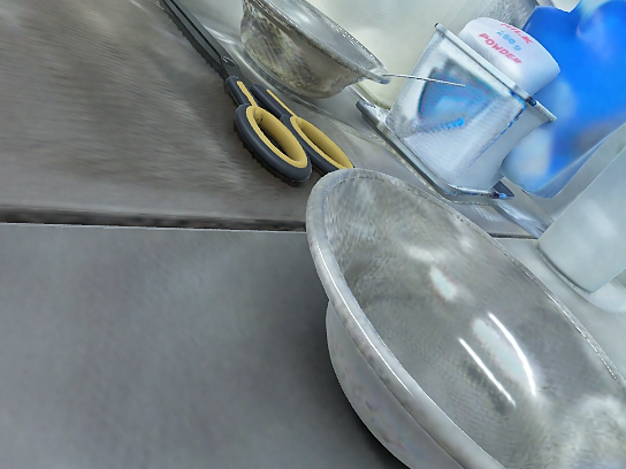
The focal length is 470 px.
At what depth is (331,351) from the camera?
0.136 m

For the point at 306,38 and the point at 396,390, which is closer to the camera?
the point at 396,390

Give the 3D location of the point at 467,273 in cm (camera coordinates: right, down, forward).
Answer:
(6.4, 1.6, 19.2)

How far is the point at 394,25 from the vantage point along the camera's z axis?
473mm

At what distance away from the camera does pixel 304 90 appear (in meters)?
0.338

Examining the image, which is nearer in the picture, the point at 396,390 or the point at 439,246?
the point at 396,390

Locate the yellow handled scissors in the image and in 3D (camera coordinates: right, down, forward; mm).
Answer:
(308,145), at (-2, -49, 259)

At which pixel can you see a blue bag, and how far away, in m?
(604, 72), 0.405 m

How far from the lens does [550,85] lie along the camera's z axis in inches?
15.88

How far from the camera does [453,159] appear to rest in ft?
1.262

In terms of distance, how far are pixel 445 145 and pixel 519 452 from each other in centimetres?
28.3

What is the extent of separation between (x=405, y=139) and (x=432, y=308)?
0.838 ft

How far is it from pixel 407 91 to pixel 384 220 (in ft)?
0.888

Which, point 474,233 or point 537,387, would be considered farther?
point 474,233

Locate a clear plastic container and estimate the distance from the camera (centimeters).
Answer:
(470,143), 37.4 centimeters

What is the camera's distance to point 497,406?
17.0cm

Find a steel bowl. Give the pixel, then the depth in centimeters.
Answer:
(403,266), 18.5 centimeters

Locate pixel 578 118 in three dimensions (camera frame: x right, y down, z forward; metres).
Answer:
(0.237, -0.103, 0.403)

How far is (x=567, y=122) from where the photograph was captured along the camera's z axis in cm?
40.1

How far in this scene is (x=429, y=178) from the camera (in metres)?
0.374

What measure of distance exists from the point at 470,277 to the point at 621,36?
0.361 metres
